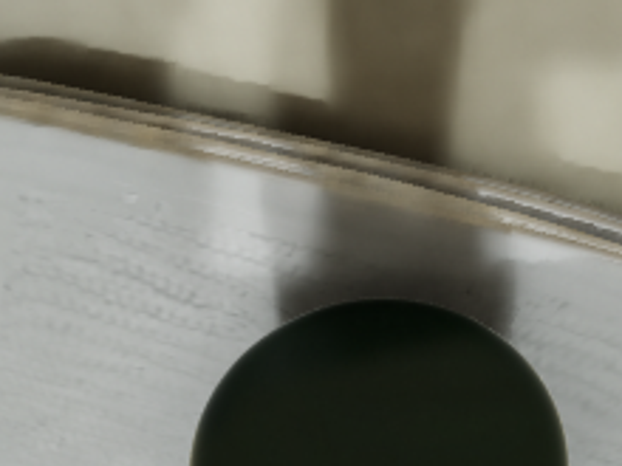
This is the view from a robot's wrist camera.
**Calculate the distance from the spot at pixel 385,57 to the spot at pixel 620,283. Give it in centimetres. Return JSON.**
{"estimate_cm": 4.9}

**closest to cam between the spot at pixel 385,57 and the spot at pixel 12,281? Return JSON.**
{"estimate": "spot at pixel 385,57"}

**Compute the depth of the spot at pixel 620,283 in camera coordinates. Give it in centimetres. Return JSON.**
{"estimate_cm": 13.7}

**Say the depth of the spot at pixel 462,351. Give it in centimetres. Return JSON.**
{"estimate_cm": 13.0}

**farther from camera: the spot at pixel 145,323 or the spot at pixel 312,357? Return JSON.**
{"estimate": "spot at pixel 145,323"}

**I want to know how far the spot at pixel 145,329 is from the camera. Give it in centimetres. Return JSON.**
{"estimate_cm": 15.6}

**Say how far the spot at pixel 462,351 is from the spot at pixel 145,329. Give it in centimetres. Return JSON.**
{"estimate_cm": 5.5}

